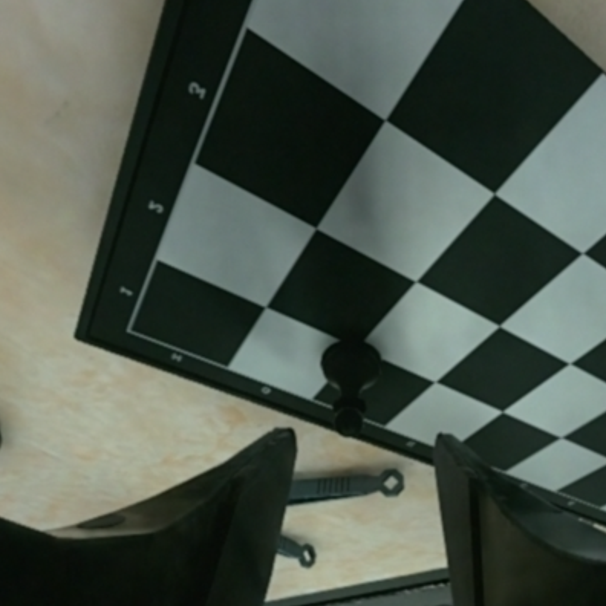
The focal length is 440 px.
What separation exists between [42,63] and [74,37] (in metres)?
0.01

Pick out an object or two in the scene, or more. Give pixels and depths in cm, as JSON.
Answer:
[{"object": "black chess pawn", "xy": [361, 361], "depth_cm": 14.9}]

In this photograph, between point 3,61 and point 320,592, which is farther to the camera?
point 320,592

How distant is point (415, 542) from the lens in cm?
35.5

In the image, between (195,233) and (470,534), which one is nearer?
(470,534)

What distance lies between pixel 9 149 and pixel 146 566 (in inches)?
6.19

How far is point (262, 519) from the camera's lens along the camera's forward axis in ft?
0.37

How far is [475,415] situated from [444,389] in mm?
23

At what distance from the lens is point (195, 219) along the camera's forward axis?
130 mm

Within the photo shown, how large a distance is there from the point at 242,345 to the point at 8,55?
0.369ft

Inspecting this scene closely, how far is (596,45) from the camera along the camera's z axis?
117 millimetres

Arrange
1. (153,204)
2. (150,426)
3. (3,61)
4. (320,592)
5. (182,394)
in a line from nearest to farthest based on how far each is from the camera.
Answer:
(153,204) → (3,61) → (182,394) → (150,426) → (320,592)

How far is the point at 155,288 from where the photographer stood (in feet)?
0.49

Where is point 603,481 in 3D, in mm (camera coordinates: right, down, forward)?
(152, 90, 197)

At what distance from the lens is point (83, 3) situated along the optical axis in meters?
0.14

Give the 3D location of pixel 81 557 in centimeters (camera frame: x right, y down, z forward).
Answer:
(-2.3, 2.8, 5.2)

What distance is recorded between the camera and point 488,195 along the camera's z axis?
0.11 metres

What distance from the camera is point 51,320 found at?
224mm
